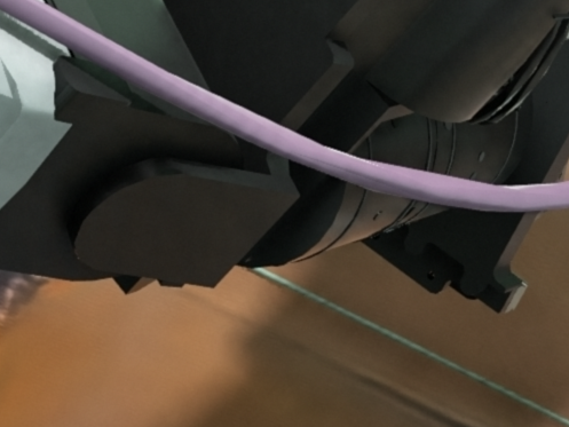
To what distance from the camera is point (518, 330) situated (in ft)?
3.430

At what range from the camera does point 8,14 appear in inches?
29.32

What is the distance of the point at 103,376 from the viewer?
1021mm

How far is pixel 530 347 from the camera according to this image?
104.2 cm

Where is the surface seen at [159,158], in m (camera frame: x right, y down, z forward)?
(-0.029, -0.013, 0.775)

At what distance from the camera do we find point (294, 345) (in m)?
1.035

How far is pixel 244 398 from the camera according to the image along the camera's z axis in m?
1.021

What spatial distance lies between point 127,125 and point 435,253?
0.197 metres

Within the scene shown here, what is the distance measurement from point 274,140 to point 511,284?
179 mm

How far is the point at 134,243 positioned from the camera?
79.0 cm

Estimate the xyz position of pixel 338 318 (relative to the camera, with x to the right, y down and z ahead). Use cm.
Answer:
(1.7, 3.3, 104.2)

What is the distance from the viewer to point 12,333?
1.028 metres

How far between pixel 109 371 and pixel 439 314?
4.16 inches

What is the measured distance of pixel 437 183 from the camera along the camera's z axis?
78.3 centimetres

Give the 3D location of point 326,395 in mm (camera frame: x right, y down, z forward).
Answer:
(13, 56, 1024)

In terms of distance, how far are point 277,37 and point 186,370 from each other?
0.239m
